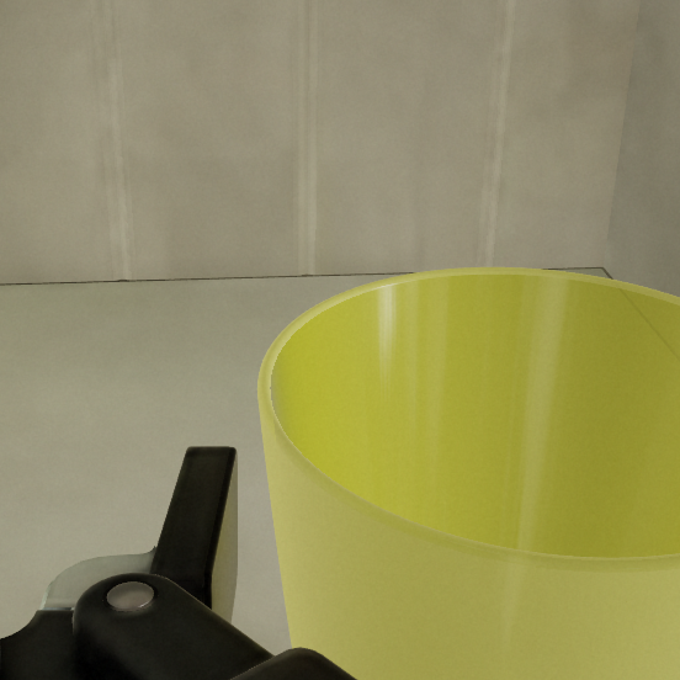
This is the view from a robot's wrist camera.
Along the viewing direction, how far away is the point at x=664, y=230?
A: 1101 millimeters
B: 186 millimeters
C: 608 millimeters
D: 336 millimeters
D
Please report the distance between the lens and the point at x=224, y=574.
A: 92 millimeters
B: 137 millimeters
B
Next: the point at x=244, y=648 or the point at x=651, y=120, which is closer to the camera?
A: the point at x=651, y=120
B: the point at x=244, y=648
B
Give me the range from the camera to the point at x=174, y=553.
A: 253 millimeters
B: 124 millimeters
B
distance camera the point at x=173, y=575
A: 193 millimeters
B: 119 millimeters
B
